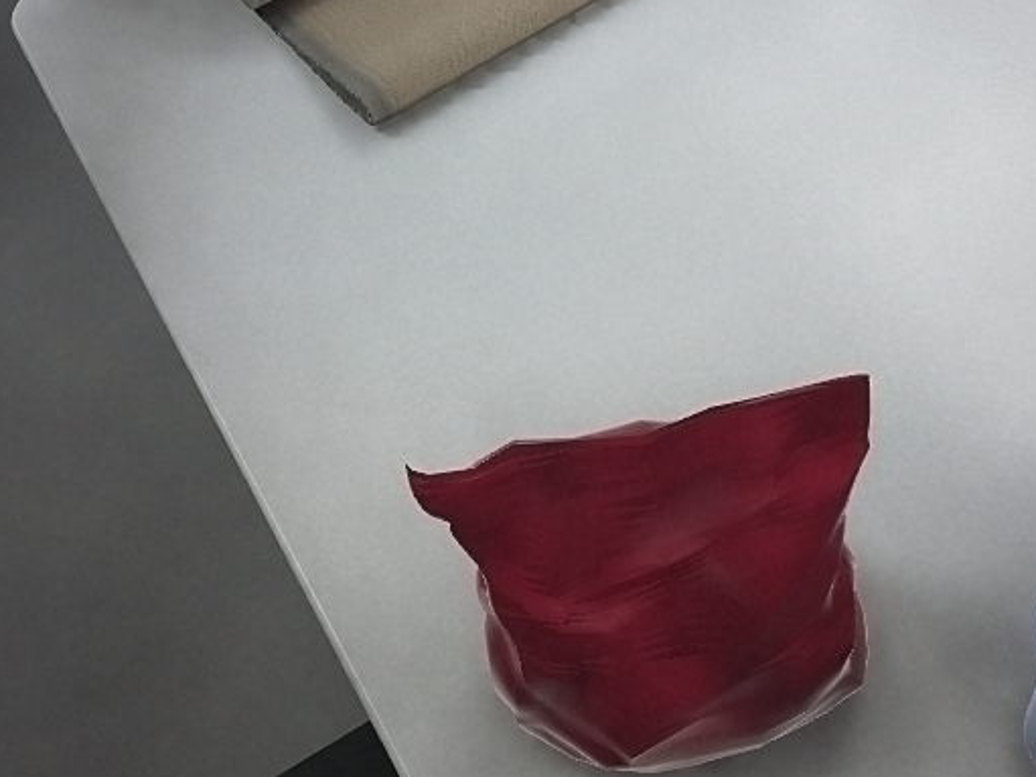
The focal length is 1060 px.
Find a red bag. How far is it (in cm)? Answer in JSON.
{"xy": [700, 520], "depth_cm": 24.8}
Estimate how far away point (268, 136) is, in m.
0.48
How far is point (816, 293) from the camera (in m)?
0.38
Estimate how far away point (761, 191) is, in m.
0.41
